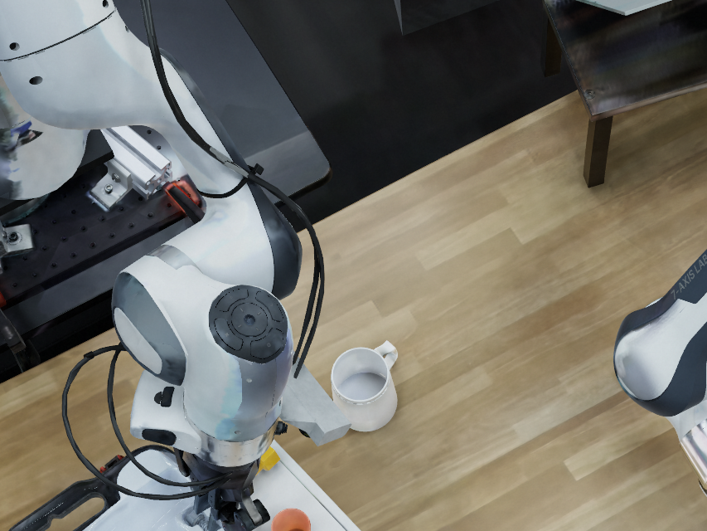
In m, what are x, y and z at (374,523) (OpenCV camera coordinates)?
(0.023, 0.283, 2.121)

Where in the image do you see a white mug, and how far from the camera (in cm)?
(376, 400), 210.1 cm

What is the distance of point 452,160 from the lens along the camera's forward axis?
2307 millimetres

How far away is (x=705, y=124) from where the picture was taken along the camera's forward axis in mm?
2308

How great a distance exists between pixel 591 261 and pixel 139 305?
0.745m

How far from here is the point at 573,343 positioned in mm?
2197

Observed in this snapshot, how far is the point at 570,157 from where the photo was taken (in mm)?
2299

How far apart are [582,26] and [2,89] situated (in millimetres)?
639

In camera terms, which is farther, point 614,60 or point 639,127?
point 639,127

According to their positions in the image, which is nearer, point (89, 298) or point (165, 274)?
point (165, 274)

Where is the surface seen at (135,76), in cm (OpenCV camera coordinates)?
(-18.2, -15.8, 161.3)

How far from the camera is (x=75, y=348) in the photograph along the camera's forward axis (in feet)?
7.318

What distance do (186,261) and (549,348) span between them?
0.648 meters

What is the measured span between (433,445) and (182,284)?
588 millimetres

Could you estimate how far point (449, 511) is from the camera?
2.121 meters

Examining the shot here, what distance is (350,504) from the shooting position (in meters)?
2.131

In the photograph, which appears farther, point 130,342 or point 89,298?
point 89,298

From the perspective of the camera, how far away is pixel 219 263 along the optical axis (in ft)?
5.513
